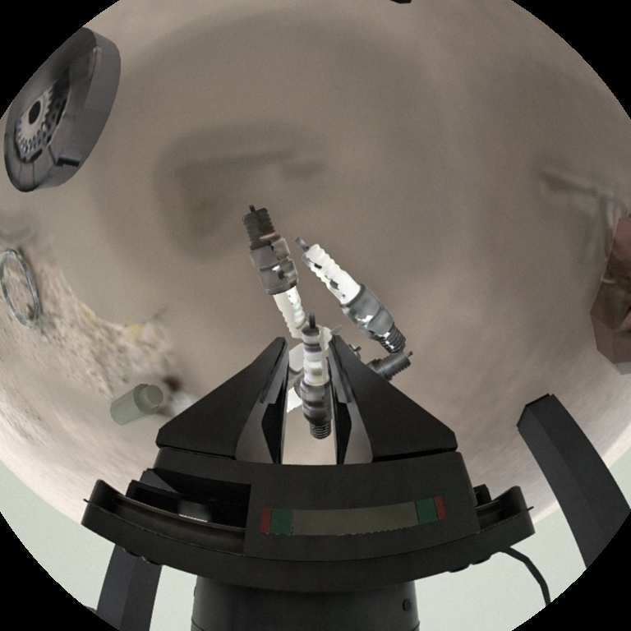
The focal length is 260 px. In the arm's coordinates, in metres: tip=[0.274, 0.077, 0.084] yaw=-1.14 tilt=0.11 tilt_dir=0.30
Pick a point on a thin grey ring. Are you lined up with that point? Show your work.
Thin grey ring: pixel (28, 276)
Where the gripper would land: (310, 343)
Error right in the picture ≈ -0.247 m
Error up in the picture ≈ 0.049 m
Picture right, in the arm's axes = (cos(yaw), sin(yaw)) = (cos(-1.14), sin(-1.14)) = (0.418, -0.909)
Picture up, in the arm's axes = (-sin(yaw), cos(yaw)) = (0.909, 0.418)
Move = error right × picture right + error up × picture up = -0.247 × (0.418, -0.909) + 0.049 × (0.909, 0.418) = (-0.059, 0.245) m
New position = tip + move = (0.274, 0.077) + (-0.059, 0.245) = (0.215, 0.322) m
Length of the move = √((-0.059)² + 0.245²) = 0.252 m
Lined up (within 0.02 m)? 0.252 ≥ 0.02, so no
